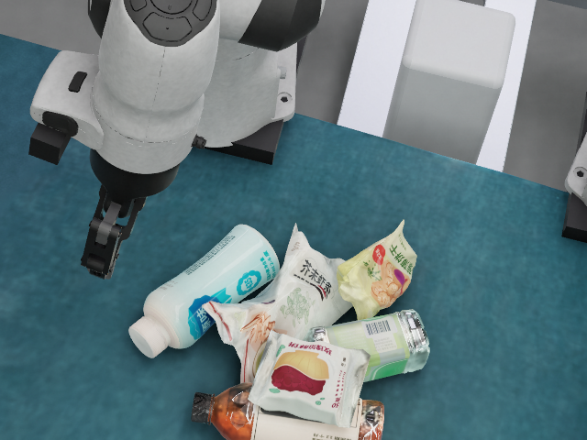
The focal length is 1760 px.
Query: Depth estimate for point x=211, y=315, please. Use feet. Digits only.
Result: 6
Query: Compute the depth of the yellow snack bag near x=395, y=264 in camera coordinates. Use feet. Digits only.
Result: 6
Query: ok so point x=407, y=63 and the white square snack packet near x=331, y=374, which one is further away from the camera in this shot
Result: point x=407, y=63
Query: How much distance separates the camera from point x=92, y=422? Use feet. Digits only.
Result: 6
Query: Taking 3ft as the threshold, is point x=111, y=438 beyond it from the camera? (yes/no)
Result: yes
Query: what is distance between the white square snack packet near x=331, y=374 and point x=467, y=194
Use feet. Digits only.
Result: 1
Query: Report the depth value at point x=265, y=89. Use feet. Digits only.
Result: 6
